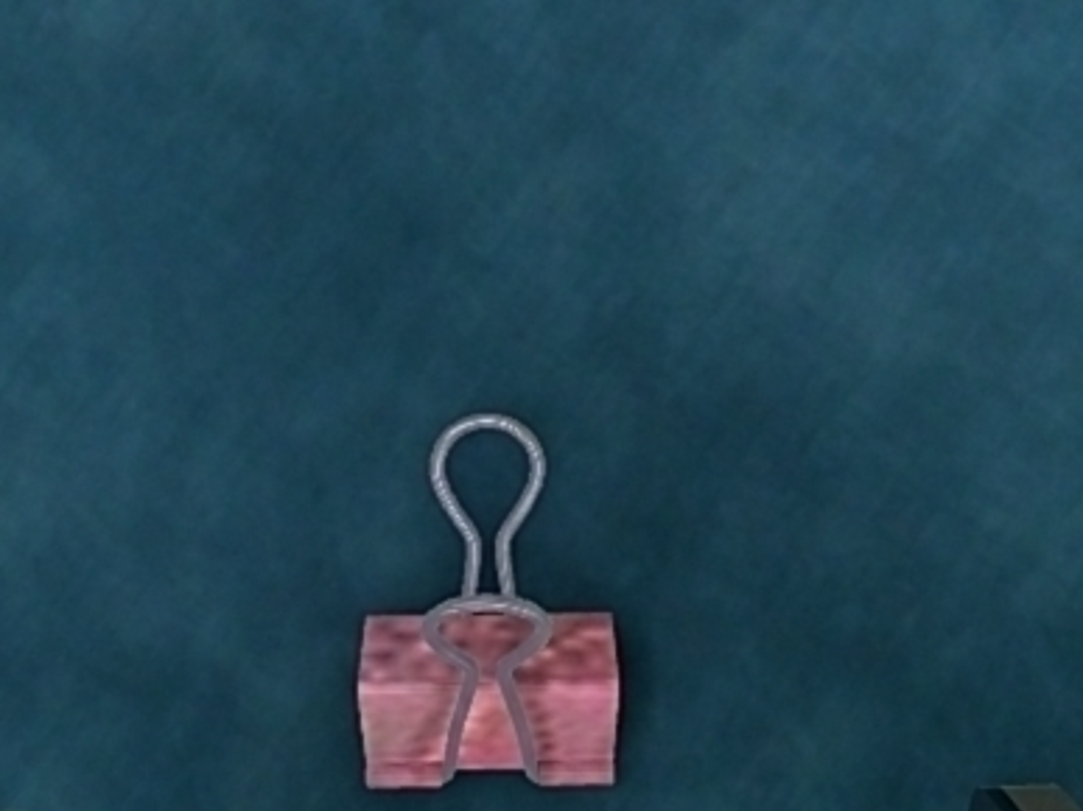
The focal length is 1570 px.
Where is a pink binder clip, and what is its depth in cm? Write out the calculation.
Location: (457, 675)
Edges: (484, 414), (489, 768)
Size in pixels = √((489 - 484)² + (768 - 414)²) = 354 px
Actual size ≈ 4.5 cm
Depth = focal length · actual size / size in pixels = 1570 · 4.5 / 354 = 20.0 cm
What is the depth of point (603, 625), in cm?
19.8
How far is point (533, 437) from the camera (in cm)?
19.9
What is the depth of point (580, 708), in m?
0.191
